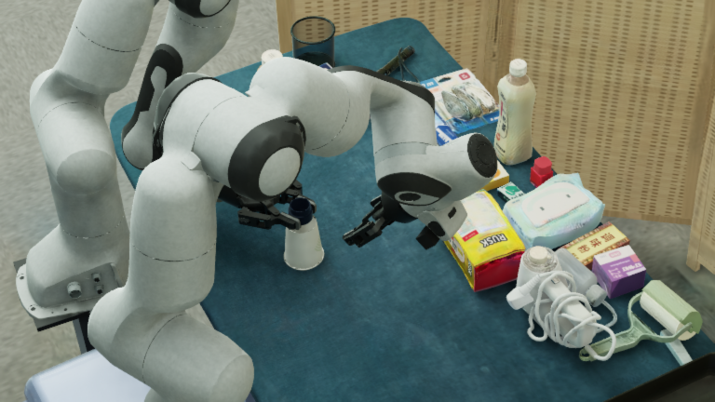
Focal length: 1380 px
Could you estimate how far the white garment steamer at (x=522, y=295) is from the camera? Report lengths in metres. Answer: around 2.29 metres
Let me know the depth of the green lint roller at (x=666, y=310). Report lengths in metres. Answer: around 2.27 metres
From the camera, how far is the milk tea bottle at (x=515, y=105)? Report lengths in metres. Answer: around 2.51 metres
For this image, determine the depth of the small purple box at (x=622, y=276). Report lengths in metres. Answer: around 2.34 metres
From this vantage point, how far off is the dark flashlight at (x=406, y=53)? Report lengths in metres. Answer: around 2.84 metres
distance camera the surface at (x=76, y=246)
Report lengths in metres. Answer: around 2.33 metres
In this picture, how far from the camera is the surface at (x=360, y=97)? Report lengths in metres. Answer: around 1.87 metres
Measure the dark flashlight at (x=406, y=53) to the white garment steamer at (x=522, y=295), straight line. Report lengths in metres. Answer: around 0.74 metres
